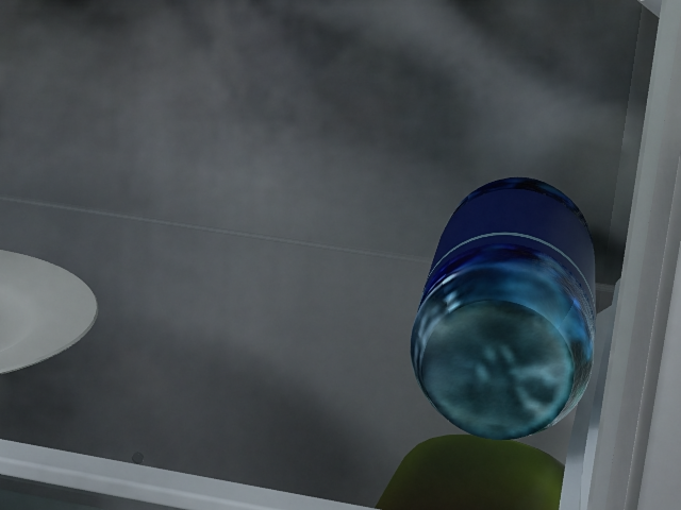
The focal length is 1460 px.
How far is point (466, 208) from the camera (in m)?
0.643
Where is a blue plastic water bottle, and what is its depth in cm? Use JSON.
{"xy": [517, 333], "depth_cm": 53.7}
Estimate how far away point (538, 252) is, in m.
0.571
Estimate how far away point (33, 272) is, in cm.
66.5
